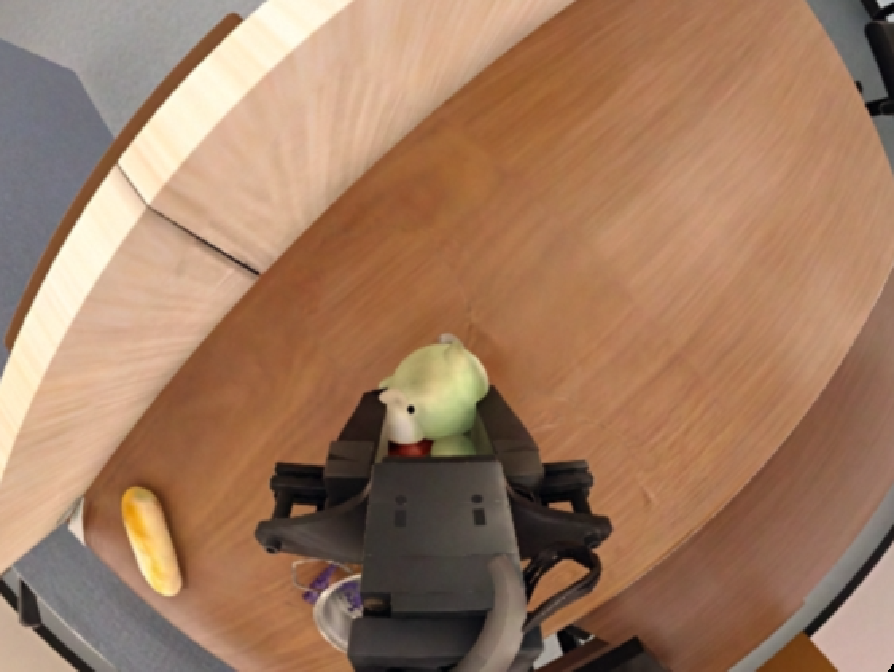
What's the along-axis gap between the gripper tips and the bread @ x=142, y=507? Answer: 1.1 centimetres
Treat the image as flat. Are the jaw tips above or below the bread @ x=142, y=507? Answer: above
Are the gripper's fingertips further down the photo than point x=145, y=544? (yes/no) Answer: no
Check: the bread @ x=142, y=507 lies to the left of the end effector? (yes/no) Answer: yes
